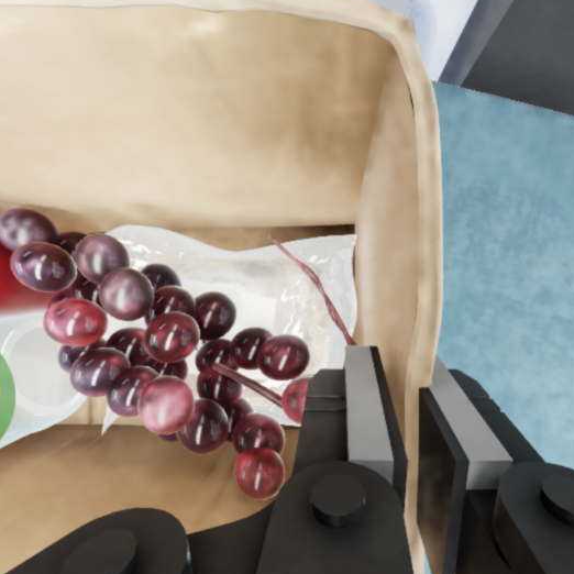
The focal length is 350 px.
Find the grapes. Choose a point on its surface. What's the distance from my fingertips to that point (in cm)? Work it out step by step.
Where the fingertips would meet: pixel (388, 404), depth: about 7.2 cm
Grapes: pixel (96, 274), depth: about 12.8 cm
Forward = object depth - fingertip depth = 12.8 - 7.2 = 5.6 cm
Right of the fingertips: about -9.8 cm
Down from the fingertips: about -3.2 cm
Total distance = sqrt(forward^2 + right^2 + down^2) = sqrt(5.6^2 + (-9.8)^2 + (-3.2)^2) = 11.7 cm
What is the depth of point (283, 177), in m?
0.119
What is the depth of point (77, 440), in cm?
19.4
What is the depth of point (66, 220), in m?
0.180
